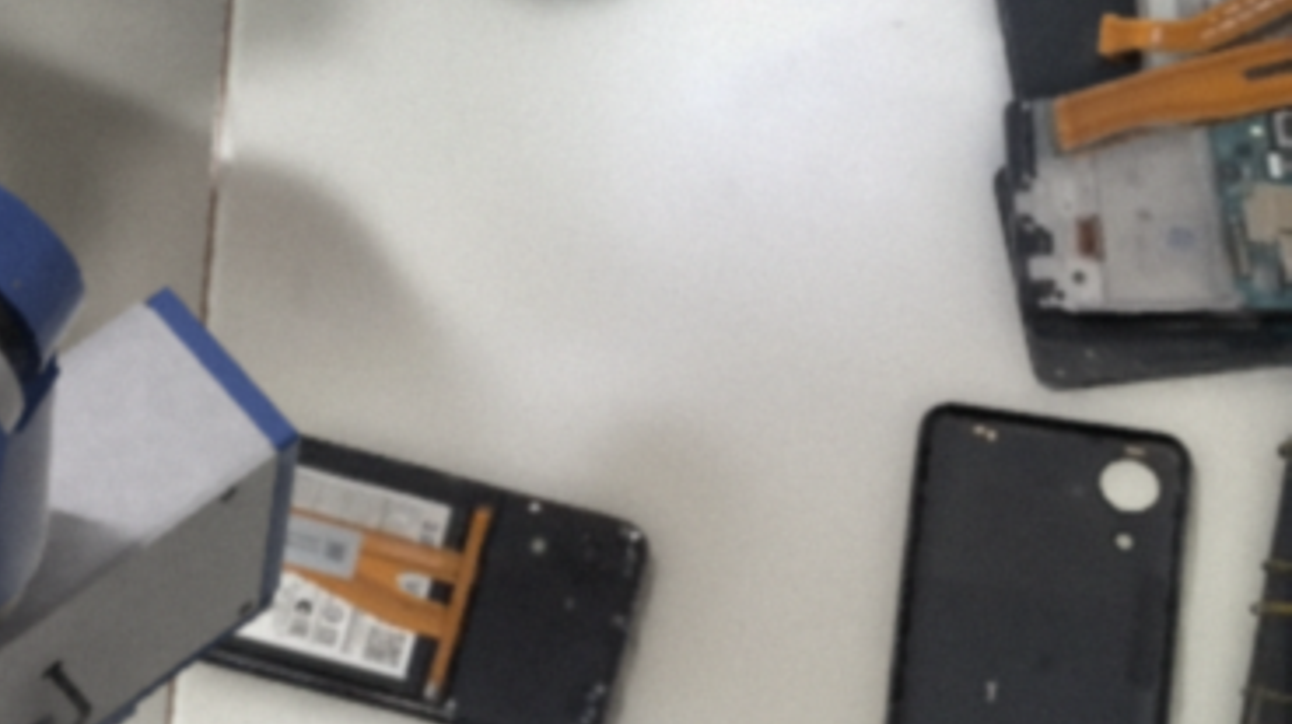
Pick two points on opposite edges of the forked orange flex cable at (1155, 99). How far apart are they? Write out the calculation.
Actual size ≈ 6.2 cm
Edge pixels: (1044, 124), (1249, 79)
Size in pixels = √((1249 − 1044)² + (124 − 79)²) = 210 px
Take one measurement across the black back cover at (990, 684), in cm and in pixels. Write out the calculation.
Actual size ≈ 7.9 cm
Edge pixels: (889, 674), (1172, 704)
Size in pixels = √((1172 − 889)² + (704 − 674)²) = 285 px
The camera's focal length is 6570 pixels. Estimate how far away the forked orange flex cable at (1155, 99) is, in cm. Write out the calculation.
Depth = focal length × actual size / size in pixels = 6570 × 6.2 / 210 = 194.0 cm
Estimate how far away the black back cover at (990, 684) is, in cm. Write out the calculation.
Depth = focal length × actual size / size in pixels = 6570 × 7.9 / 285 = 182.1 cm
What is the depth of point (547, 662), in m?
1.805
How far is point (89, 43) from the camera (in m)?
1.898
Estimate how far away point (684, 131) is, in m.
1.885
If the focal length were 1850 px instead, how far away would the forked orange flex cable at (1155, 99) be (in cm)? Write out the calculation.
Depth = focal length × actual size / size in pixels = 1850 × 6.2 / 210 = 54.6 cm
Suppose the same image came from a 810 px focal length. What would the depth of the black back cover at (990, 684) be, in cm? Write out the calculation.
Depth = focal length × actual size / size in pixels = 810 × 7.9 / 285 = 22.5 cm
